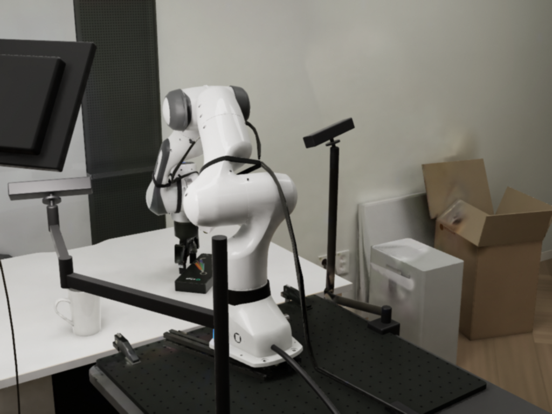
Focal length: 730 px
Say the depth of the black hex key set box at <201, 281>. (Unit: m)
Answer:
2.16 meters
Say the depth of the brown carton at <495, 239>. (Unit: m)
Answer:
3.32 meters
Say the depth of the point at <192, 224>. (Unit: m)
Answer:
2.24 meters
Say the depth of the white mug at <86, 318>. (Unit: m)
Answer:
1.87 meters
